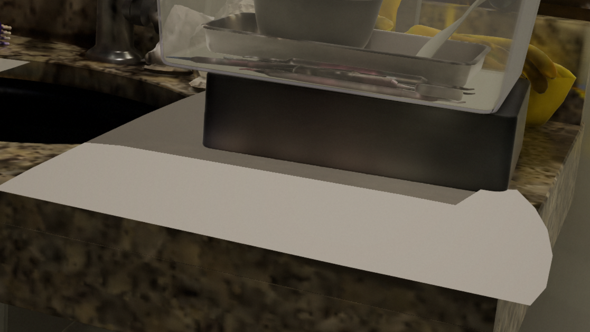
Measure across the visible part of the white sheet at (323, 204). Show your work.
Physical size ≈ 30.5 cm
Opposite edges: (68, 150), (552, 253)
Size in pixels = √((552 − 68)² + (253 − 150)²) = 495 px
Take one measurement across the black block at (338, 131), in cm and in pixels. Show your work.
Physical size ≈ 20.9 cm
Opposite edges: (202, 129), (523, 135)
Size in pixels = √((523 − 202)² + (135 − 129)²) = 321 px
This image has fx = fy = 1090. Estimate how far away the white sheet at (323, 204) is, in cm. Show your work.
Depth = focal length × physical size / size in pixels = 1090 × 30.5 / 495 = 67.2 cm
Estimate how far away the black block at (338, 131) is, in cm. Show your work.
Depth = focal length × physical size / size in pixels = 1090 × 20.9 / 321 = 71.0 cm
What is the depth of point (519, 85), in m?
0.775
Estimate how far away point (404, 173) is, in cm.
70.0
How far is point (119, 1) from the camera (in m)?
0.983
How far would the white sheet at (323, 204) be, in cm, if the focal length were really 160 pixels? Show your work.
Depth = focal length × physical size / size in pixels = 160 × 30.5 / 495 = 9.9 cm
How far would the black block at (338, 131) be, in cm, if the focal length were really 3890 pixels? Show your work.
Depth = focal length × physical size / size in pixels = 3890 × 20.9 / 321 = 253.3 cm
